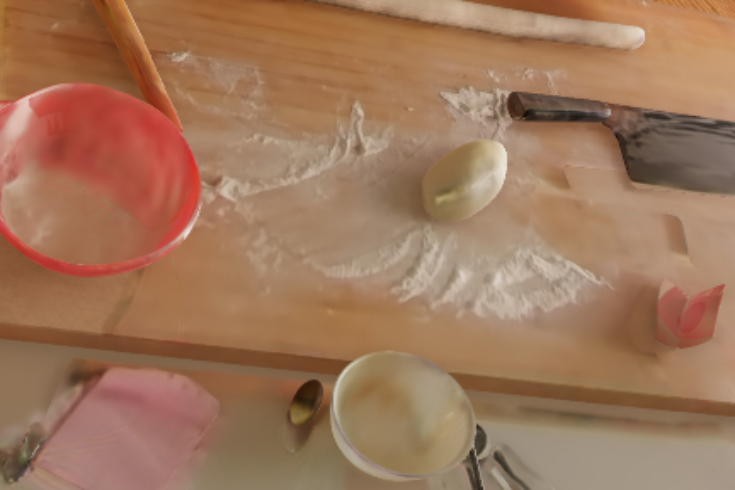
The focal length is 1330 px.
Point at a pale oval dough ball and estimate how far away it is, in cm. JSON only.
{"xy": [443, 182], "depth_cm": 113.0}
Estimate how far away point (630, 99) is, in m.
1.33
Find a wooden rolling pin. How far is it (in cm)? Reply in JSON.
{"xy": [142, 72], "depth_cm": 109.5}
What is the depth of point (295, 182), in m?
1.11
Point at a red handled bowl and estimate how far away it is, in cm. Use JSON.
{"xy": [63, 179], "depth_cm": 102.6}
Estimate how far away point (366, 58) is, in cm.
123.2
